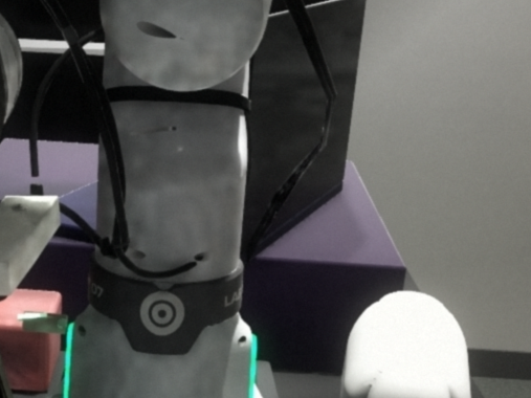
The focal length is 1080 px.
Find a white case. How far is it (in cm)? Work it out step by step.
Location: (426, 349)
Edge pixels: (343, 367), (470, 388)
Span in the image = sqrt((470 - 343)**2 + (388 - 367)**2) = 129 px
Real span ~ 10.8 cm
Depth = focal length * real span / span in the image = 1080 * 10.8 / 129 = 90.4 cm
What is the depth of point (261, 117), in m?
0.991
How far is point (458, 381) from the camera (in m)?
0.905
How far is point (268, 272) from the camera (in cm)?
107.1
